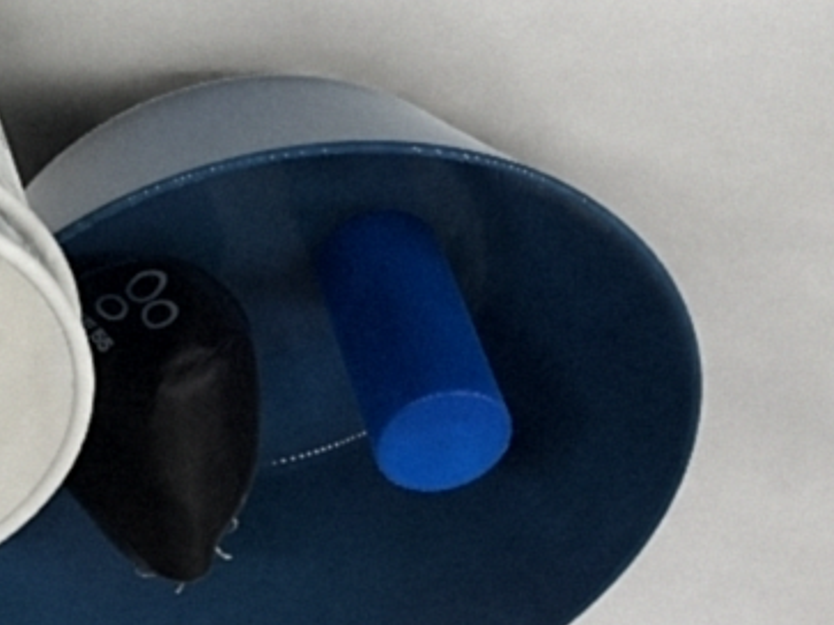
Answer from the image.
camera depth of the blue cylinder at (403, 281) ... 509 mm
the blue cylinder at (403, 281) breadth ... 29 mm
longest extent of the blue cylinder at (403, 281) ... 67 mm
